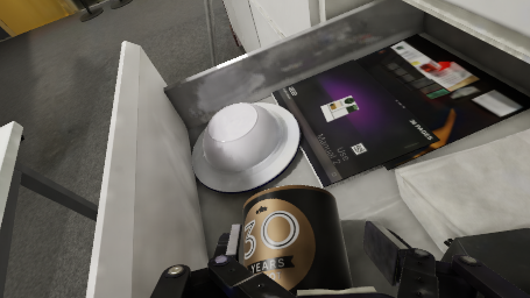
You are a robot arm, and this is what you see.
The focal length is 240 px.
For the next grasp on the black coffee machine booklet at (x=358, y=119), shift left or shift right? Use a full sentence. Answer: With the gripper as reference, the black coffee machine booklet at (x=358, y=119) sits to the right.
With 120 millimetres more along my pointing direction, would I still be short of the black coffee machine booklet at (x=358, y=119)? (Y/N) Answer: Y
